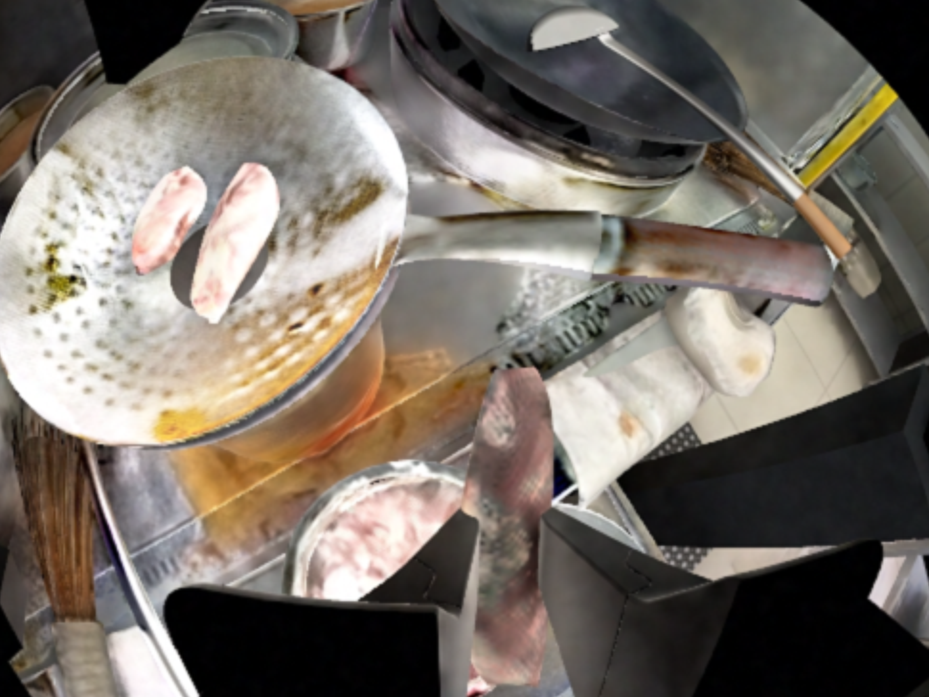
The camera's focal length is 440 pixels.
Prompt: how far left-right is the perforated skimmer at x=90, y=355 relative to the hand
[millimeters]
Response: Left 198 mm

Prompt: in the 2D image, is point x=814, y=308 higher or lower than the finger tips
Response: Higher

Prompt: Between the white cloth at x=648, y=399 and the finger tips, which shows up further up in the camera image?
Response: The white cloth at x=648, y=399

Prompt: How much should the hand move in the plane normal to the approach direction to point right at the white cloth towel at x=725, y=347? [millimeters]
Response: Right 229 mm; up 21 mm

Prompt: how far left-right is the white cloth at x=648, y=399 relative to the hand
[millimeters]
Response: Right 159 mm

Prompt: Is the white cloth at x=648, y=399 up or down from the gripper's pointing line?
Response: Down

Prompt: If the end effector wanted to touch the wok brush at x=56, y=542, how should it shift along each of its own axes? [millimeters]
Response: Left 338 mm; down 117 mm; forward 111 mm

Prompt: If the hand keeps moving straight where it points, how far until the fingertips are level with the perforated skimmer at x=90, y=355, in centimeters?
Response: 7.4 cm

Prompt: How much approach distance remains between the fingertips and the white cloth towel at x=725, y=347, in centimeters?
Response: 23.5 cm

